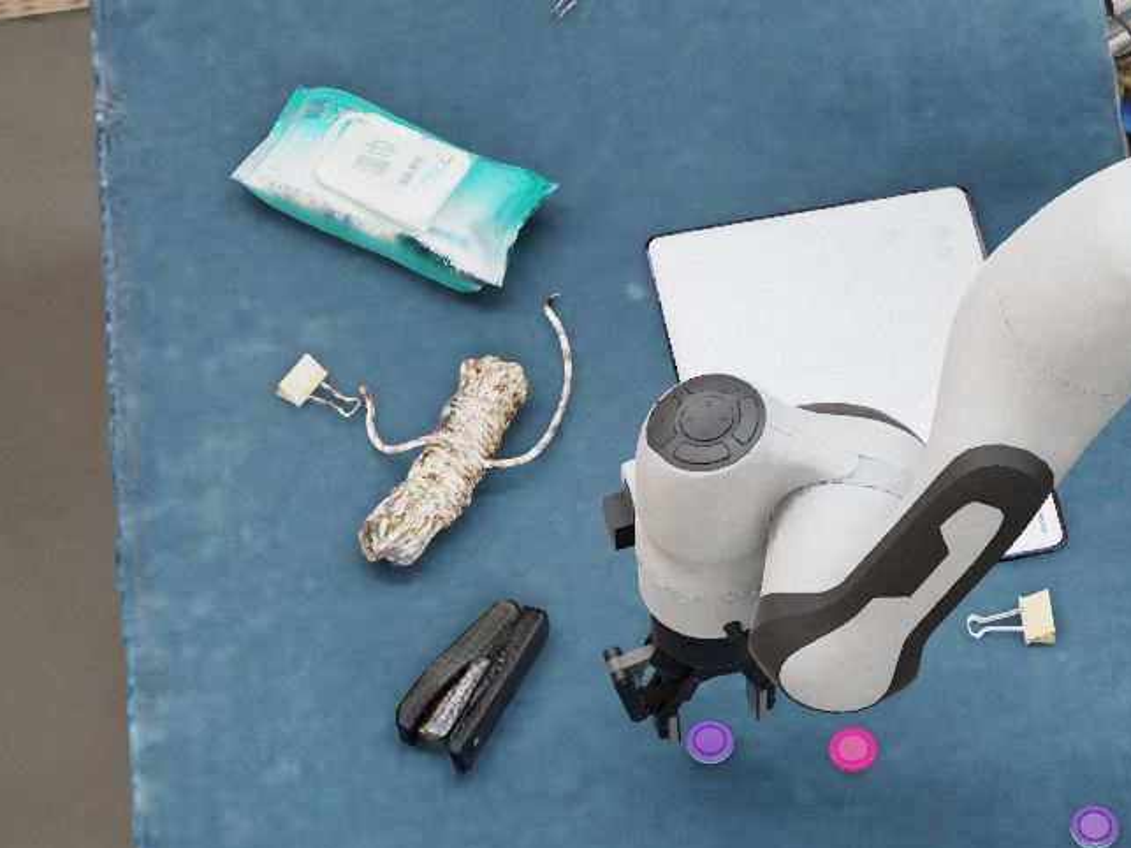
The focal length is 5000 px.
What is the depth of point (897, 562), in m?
2.82
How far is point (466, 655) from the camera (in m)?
3.25
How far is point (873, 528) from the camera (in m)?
2.90
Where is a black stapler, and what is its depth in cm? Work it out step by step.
Location: (484, 667)
Edge pixels: (431, 743), (515, 601)
Apparent span = √((515 − 431)² + (743 − 601)²) = 165 px
True span ≈ 11.3 cm
Distance = focal length × true span / apparent span = 5000 × 11.3 / 165 = 342.4 cm
